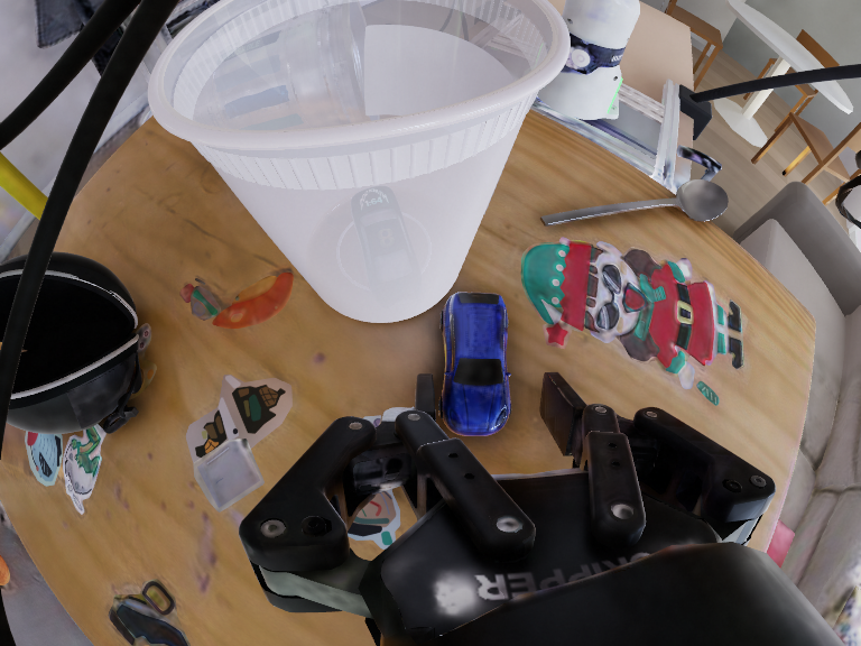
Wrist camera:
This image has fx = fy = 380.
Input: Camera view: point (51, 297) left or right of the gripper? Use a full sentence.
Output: From the hand's current position, point (51, 297) is to the left.
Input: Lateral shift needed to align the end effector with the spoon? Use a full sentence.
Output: Compared with the fingertips, the spoon sits off to the side by 18.7 centimetres right.
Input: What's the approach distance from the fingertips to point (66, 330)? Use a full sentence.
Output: Looking down the gripper's axis, the fingertips are behind point (66, 330) by 2.2 centimetres.
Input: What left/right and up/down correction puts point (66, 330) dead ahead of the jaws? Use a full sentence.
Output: The planar move that aligns the end effector with point (66, 330) is 27.9 centimetres left and 2.3 centimetres up.
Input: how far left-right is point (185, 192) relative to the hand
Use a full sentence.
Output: I need to move sideways to line up with point (185, 192), and the move is 19.8 centimetres left.
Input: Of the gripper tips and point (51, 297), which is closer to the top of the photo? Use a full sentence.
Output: Point (51, 297) is closer to the top edge than the gripper tips.
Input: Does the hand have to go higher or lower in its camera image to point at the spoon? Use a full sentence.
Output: Per the wrist feed, pointing the jaws at the spoon needs a move up.
